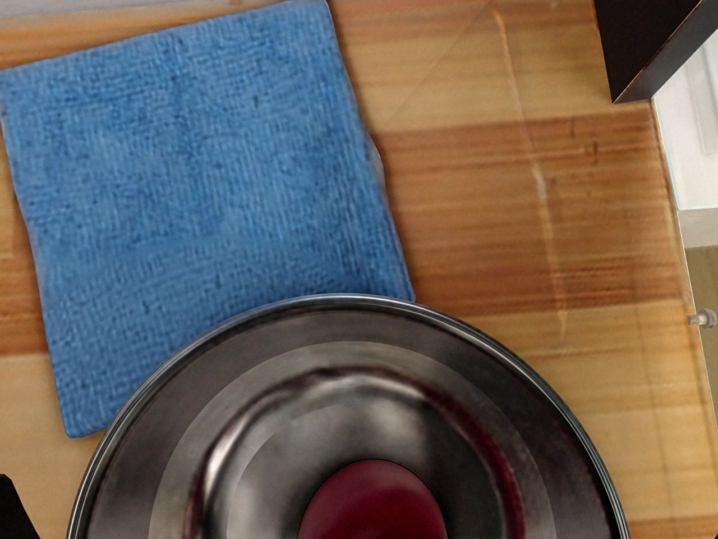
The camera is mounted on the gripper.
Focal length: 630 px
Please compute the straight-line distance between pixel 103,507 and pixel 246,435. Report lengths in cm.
That's roughly 4.6 cm.

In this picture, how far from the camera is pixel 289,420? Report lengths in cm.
17.7 cm from the camera.

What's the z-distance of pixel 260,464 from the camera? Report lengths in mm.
Approximately 174 mm.

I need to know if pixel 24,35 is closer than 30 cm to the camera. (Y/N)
Y

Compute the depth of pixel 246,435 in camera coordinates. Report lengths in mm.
It's roughly 176 mm from the lens.

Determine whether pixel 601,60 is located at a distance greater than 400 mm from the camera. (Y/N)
N

